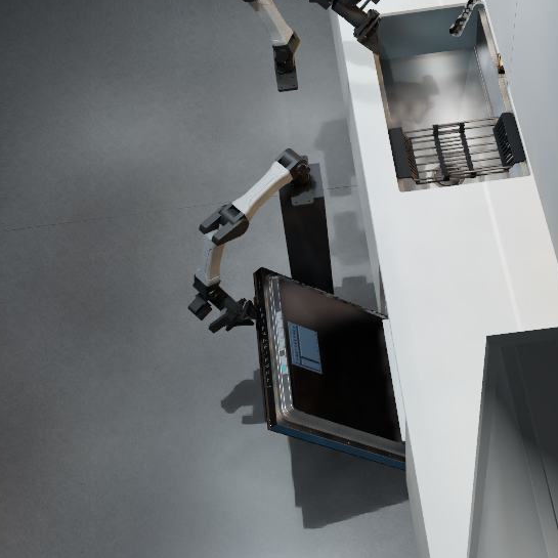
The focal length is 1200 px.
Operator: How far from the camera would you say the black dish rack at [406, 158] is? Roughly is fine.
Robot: Approximately 13 feet.
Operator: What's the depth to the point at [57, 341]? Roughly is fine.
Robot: Approximately 15 feet.
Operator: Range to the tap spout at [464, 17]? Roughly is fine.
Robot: Approximately 12 feet.
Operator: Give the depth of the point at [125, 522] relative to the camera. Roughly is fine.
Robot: Approximately 14 feet.
